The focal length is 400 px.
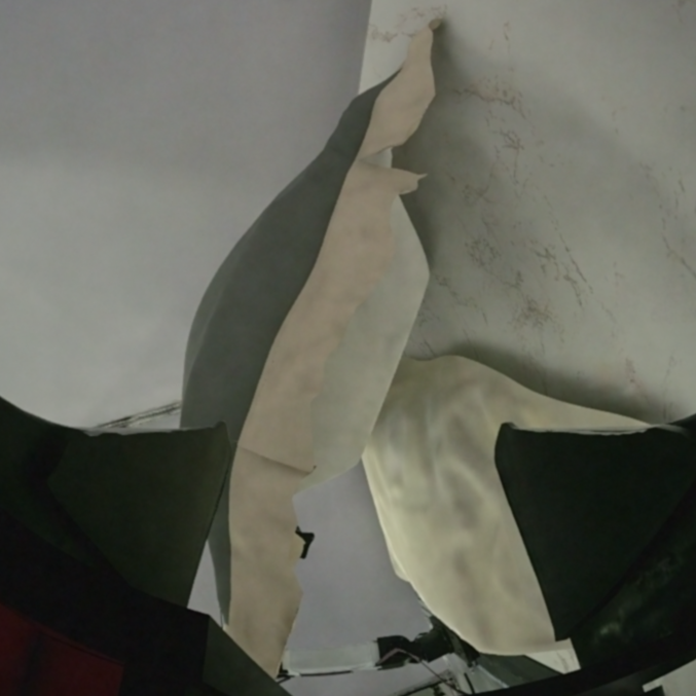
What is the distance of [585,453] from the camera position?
0.221 ft

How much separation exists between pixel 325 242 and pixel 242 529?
0.529 ft

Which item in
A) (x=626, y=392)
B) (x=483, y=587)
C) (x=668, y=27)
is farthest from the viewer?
(x=483, y=587)

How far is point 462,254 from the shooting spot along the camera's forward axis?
0.326 metres

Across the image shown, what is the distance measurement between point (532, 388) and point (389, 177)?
18.8cm

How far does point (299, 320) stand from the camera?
206mm

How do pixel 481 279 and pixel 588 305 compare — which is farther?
pixel 481 279

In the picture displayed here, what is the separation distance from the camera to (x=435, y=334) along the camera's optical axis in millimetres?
424

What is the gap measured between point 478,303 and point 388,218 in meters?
0.150

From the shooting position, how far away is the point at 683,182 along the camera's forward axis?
0.122 metres

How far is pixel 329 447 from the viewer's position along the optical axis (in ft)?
0.859

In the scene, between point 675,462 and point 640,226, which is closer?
point 675,462

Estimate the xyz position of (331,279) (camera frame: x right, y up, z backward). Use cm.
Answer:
(-0.9, 3.6, -20.9)

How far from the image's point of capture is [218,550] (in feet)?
0.570

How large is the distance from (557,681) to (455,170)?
0.324 meters

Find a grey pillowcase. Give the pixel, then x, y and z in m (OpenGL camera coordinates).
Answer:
[326, 300], at (-0.011, 0.024, -0.202)

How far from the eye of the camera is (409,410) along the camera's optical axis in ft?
1.420

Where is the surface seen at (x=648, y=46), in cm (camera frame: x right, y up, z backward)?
(13.3, 13.4, -10.5)
